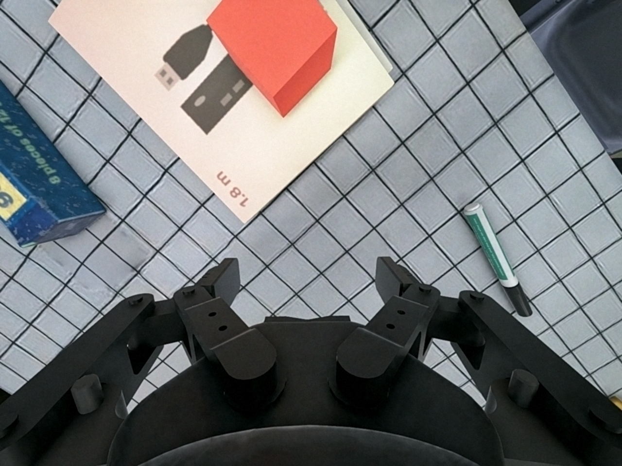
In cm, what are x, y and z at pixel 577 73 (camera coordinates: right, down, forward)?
(38.5, -23.1, 33.7)

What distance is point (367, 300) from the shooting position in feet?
0.887

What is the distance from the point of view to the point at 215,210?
246mm

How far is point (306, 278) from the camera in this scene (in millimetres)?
264

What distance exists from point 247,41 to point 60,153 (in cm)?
24.2

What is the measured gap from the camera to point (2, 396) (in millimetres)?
594

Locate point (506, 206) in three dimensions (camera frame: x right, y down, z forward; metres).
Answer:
(0.204, -0.028, 0.243)

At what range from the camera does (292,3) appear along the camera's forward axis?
0.394 feet

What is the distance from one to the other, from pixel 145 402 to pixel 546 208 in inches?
13.72

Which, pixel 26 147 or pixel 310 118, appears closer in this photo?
pixel 310 118

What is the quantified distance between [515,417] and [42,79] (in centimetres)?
39.0

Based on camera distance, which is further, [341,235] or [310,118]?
[341,235]

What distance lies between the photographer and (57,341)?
0.939 ft

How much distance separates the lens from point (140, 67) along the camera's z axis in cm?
17.1

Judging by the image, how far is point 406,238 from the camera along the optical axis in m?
0.252

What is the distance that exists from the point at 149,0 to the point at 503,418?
0.280 m

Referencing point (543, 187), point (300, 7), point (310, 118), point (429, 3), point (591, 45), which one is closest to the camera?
point (300, 7)
